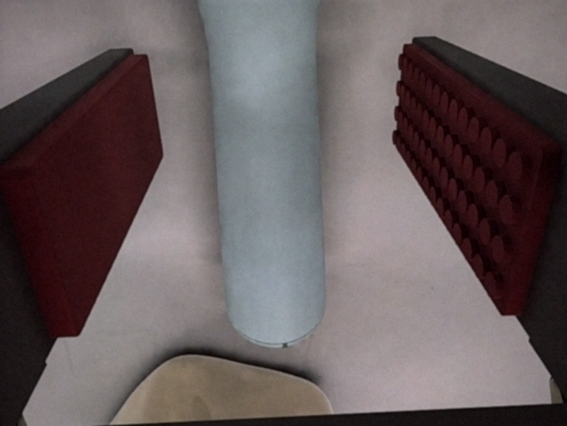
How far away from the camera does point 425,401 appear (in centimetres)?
24.2

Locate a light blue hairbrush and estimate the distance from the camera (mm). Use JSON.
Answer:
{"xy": [281, 208], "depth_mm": 110}

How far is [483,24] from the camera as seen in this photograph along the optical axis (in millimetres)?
124

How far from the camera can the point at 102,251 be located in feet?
0.218

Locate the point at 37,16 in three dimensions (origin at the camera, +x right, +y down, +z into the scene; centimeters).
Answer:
(-5.3, -4.2, 10.6)

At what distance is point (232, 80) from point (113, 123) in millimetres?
26

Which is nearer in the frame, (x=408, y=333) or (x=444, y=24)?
(x=444, y=24)

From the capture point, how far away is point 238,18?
3.23 inches

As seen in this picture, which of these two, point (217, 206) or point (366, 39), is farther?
point (217, 206)

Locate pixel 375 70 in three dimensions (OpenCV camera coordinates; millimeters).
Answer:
(23, -36, 127)

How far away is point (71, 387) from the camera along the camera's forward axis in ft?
0.627

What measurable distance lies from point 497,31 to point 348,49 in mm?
39

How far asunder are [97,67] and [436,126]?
0.055 m

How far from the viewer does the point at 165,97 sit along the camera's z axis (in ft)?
0.402

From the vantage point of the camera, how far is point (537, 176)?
0.162 ft

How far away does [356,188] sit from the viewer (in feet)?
0.494

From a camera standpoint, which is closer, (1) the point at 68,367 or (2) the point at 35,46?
(2) the point at 35,46

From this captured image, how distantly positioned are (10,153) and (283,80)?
2.04 inches
